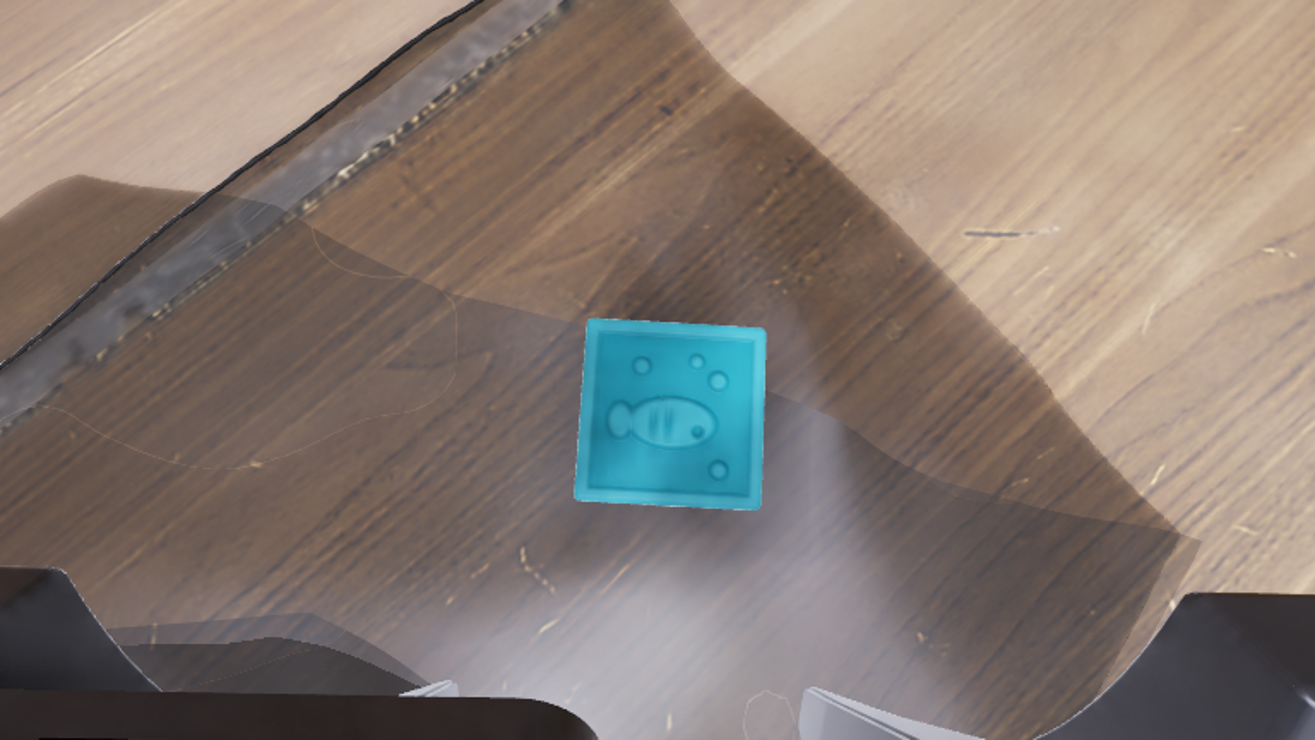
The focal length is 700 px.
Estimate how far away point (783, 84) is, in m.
0.286
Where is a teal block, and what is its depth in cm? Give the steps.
Position in the image: (670, 403)
Edges: (667, 506), (678, 322)
Apparent size = sqrt((678 - 667)**2 + (506 - 322)**2) = 184 px
True size ~ 5.4 cm
Depth = focal length * true size / apparent size = 700 * 5.4 / 184 = 20.5 cm
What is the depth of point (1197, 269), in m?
0.276
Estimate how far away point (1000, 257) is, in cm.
27.5
